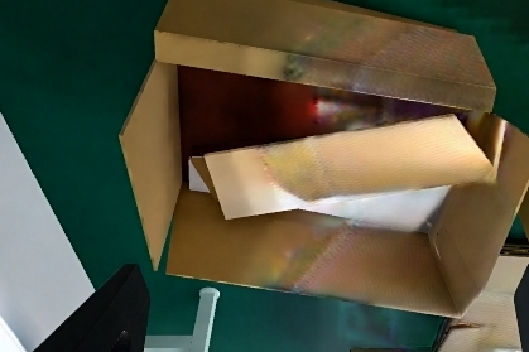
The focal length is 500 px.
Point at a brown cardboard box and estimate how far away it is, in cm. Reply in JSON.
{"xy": [287, 149], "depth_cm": 64.1}
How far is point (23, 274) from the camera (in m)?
0.369
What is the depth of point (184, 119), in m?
0.815
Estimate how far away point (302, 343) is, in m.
1.684
